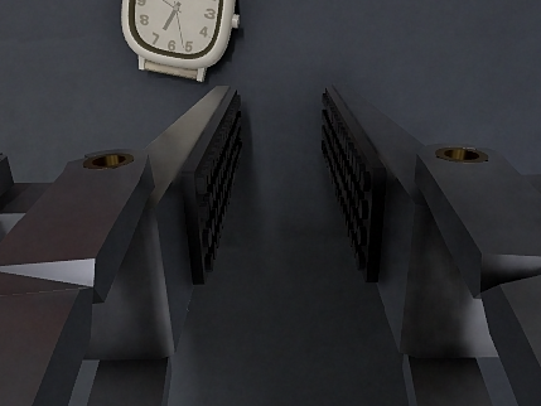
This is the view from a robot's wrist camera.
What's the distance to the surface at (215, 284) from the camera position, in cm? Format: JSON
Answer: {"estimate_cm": 15.5}
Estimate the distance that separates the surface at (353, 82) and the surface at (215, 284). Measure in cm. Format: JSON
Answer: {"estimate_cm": 8.5}
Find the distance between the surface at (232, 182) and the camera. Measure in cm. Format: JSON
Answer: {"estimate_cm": 10.7}
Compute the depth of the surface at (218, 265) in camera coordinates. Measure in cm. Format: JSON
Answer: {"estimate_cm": 15.4}
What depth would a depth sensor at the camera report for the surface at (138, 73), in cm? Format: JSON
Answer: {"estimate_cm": 15.1}
